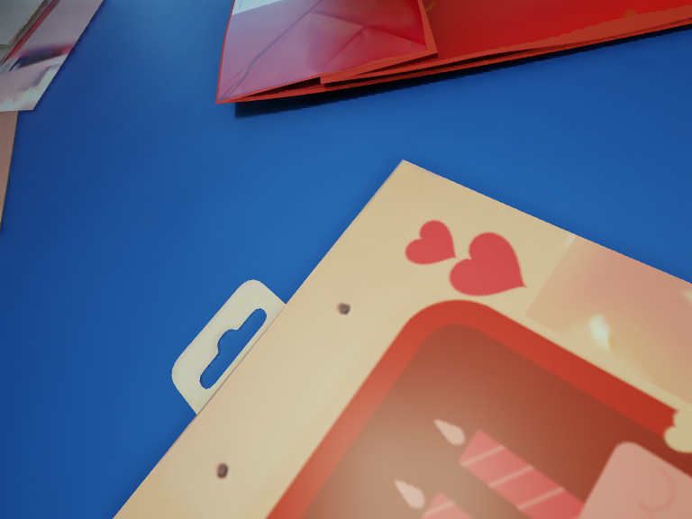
Comparing pixel 473,74 with pixel 204,18, the nearer to the camera is pixel 473,74.
Comparing pixel 663,434 with pixel 77,465, the nearer to the camera is pixel 663,434.
Comparing pixel 178,250 with pixel 665,154, the nearer to the camera is pixel 665,154.
The distance from pixel 77,465 to pixel 178,250 is 9 cm.
